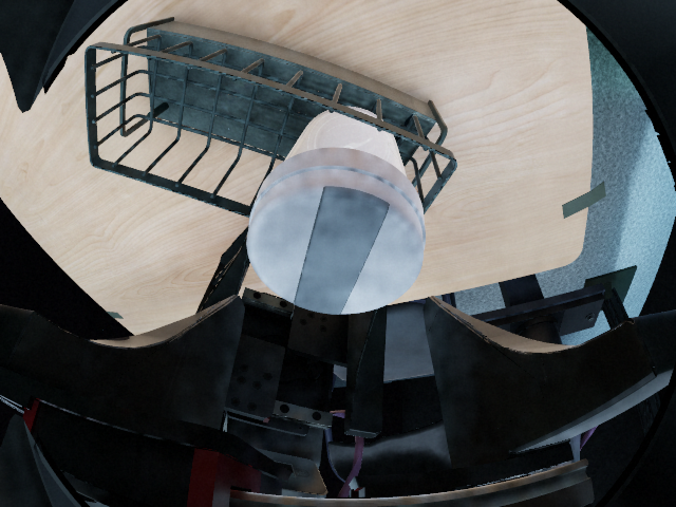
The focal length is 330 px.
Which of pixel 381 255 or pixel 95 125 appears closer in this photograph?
pixel 381 255

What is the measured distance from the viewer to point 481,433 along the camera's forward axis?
8.3 cm

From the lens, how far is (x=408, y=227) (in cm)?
12.7

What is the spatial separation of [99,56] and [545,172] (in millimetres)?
441

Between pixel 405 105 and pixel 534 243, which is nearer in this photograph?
pixel 405 105

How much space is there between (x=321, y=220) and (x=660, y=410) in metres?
0.121

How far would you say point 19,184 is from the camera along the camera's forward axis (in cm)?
32.7

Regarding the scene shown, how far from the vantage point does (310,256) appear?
14.0 cm

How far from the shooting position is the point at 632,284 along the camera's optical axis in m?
1.179

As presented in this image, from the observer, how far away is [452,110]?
0.241 metres

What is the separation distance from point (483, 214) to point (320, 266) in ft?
0.759

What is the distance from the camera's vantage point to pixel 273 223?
130 mm

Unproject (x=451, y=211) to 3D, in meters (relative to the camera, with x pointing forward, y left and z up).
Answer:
(0.312, -0.113, 0.041)

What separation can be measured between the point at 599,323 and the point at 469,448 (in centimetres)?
197.1

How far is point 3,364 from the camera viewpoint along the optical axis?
30mm

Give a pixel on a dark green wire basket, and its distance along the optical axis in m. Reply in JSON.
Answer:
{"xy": [209, 64], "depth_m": 0.144}

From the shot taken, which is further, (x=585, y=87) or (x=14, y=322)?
(x=585, y=87)

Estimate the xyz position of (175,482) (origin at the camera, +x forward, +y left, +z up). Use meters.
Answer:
(0.025, 0.017, -0.023)
